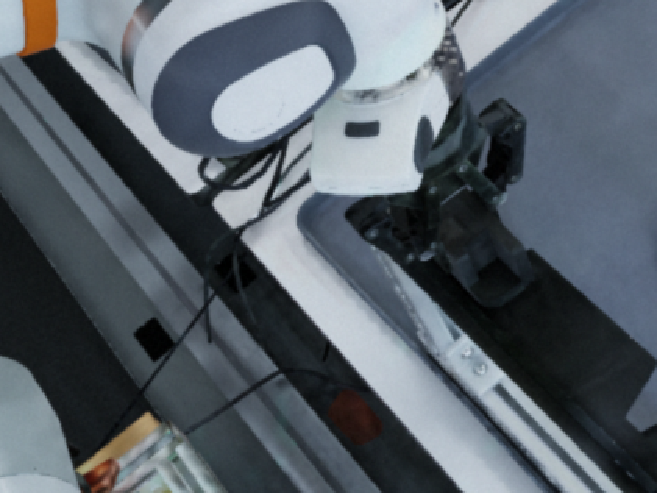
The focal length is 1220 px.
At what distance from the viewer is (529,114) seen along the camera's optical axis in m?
1.313

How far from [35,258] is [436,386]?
145.1 cm

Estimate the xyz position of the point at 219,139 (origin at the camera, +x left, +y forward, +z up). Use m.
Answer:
(0.057, 0.649, 0.056)

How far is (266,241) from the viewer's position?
1354 mm

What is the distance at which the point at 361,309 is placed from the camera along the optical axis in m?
1.259

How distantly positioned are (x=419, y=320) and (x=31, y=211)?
1.030 meters

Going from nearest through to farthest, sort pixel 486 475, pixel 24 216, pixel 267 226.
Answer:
pixel 486 475
pixel 267 226
pixel 24 216

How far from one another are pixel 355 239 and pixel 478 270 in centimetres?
42.9

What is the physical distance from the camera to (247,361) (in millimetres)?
1465

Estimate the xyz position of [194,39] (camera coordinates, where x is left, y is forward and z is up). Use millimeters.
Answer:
(68, 622, 105)

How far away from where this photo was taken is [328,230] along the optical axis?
52.24 inches

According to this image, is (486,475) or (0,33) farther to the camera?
(486,475)

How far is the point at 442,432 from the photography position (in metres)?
1.150

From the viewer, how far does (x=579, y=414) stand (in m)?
0.806

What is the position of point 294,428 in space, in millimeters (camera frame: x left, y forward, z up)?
(38, 1392, -205)

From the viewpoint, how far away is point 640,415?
1.084 m

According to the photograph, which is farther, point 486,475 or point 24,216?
point 24,216

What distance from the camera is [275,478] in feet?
5.012

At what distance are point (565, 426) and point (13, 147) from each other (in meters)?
1.429

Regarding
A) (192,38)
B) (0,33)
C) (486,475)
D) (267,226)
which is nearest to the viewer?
(192,38)

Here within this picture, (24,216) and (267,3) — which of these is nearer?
(267,3)

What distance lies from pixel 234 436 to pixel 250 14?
102.7 centimetres

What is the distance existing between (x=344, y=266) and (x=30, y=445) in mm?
547
